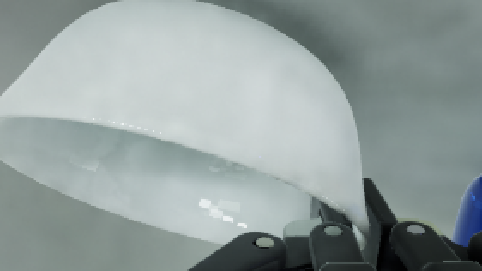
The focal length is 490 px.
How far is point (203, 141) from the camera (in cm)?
9.9
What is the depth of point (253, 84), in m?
0.111
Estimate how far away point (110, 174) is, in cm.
19.5
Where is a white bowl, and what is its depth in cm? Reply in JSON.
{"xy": [163, 127], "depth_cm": 9.8}
